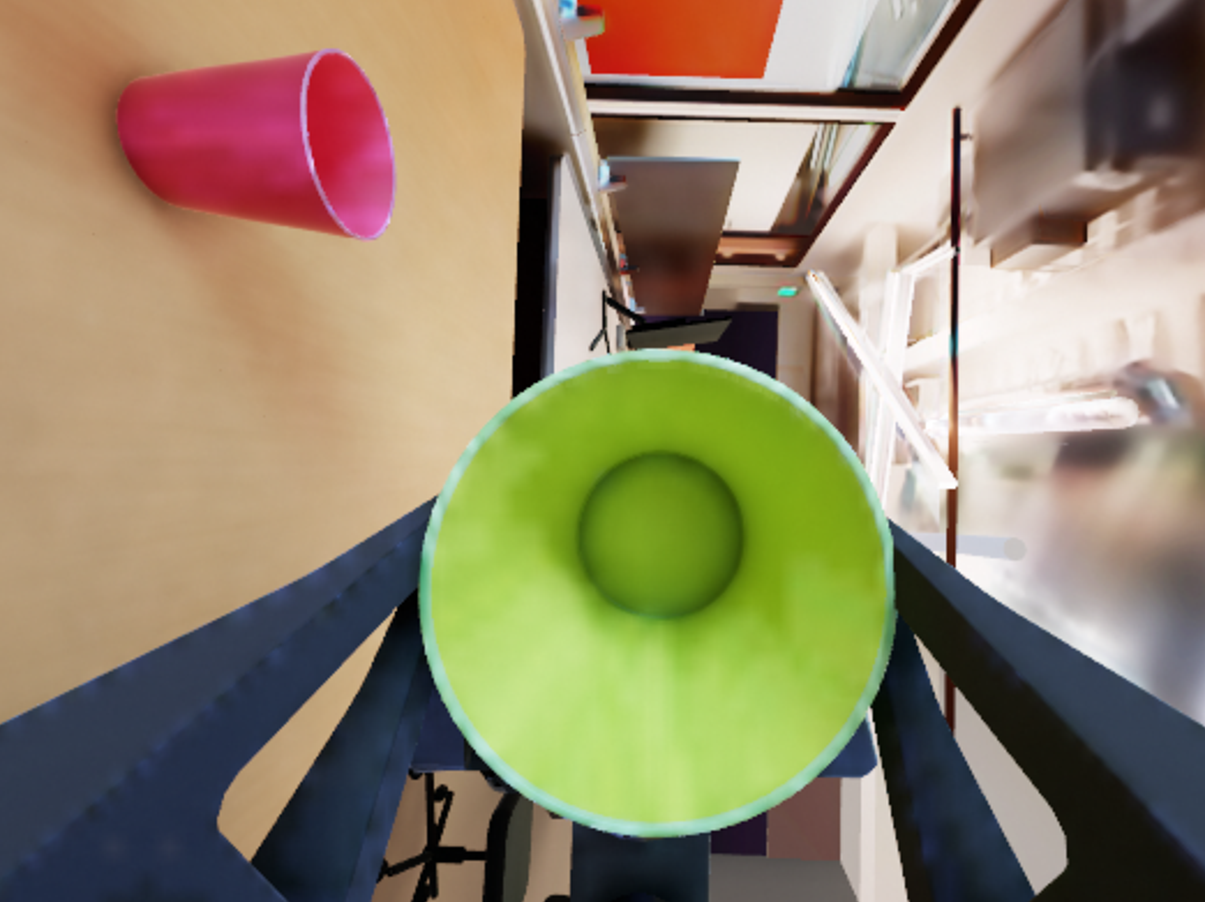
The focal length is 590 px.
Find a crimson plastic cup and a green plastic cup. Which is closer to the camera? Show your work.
Crimson plastic cup: at (250, 139), depth ≈ 22.7 cm
Green plastic cup: at (617, 670), depth ≈ 13.7 cm
Comparison: 13.7 < 22.7
Answer: green plastic cup
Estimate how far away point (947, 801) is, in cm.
8.6
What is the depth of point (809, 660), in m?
0.111
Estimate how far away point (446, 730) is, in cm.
16.2
